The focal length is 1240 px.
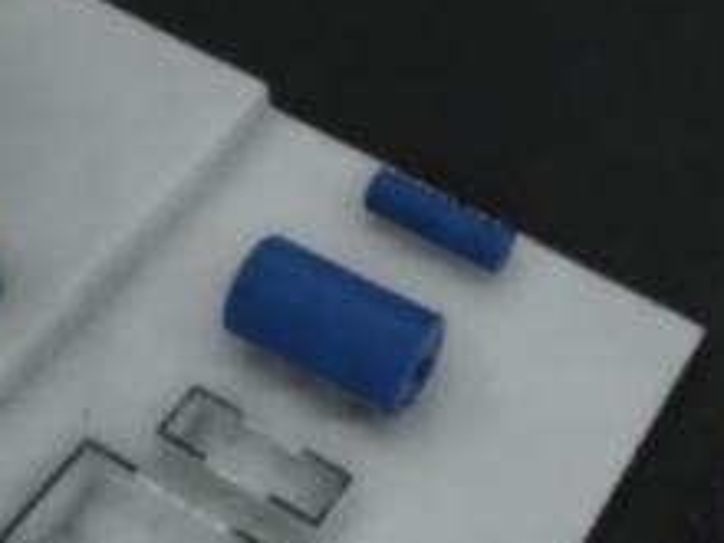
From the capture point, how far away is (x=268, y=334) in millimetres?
360

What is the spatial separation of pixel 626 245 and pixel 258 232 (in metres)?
0.124

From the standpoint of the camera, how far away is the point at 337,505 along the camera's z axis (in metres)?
0.342

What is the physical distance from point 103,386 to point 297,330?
64 mm

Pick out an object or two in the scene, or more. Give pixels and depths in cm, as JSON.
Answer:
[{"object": "thin blue cylinder", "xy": [383, 199], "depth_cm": 40.3}, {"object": "large blue cylinder", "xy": [271, 287], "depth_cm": 35.8}]

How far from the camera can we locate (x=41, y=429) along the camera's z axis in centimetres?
36.6

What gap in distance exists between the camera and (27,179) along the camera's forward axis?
40.2 centimetres

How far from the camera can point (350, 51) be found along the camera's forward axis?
0.468m

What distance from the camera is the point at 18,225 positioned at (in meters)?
0.392

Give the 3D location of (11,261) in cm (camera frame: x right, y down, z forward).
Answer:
(-10.5, -0.3, 38.4)

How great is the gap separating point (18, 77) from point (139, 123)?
0.046m

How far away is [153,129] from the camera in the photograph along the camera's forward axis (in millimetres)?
416

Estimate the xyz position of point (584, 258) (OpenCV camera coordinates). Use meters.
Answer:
(0.075, -0.004, 0.414)

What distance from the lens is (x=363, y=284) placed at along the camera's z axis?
14.19 inches
